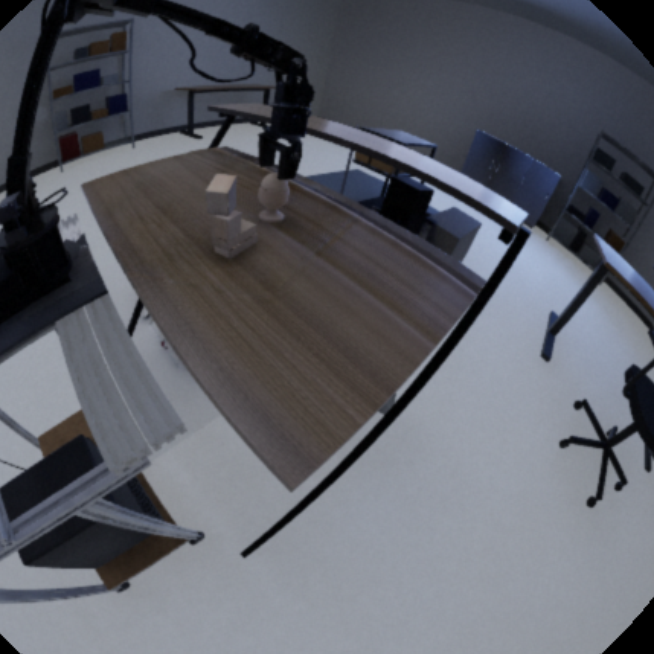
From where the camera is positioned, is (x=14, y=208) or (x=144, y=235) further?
(x=144, y=235)

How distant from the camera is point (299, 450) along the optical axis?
23.0cm

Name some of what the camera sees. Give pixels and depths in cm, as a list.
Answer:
- block (224, 203): 32.6 cm
- cup (269, 201): 42.8 cm

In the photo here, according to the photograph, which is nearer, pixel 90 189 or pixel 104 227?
pixel 104 227

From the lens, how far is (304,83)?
302 millimetres

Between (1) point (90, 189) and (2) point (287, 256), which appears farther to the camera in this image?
(1) point (90, 189)

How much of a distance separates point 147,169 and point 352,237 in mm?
544

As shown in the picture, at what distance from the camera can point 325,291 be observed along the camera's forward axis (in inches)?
14.49

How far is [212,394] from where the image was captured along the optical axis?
24.7cm

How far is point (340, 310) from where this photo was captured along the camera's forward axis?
35.1 centimetres

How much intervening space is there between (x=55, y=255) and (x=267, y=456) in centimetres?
34.7

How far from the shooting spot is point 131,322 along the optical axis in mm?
896

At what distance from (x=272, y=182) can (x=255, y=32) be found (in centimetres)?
22.7

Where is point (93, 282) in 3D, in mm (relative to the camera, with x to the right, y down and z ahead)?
(-288, -57, 288)

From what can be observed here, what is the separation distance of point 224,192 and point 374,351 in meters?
0.253

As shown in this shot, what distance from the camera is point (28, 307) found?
0.238 m

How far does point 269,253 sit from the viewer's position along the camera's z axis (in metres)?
0.400

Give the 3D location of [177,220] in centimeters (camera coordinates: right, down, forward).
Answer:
(-24.2, -17.7, 42.5)
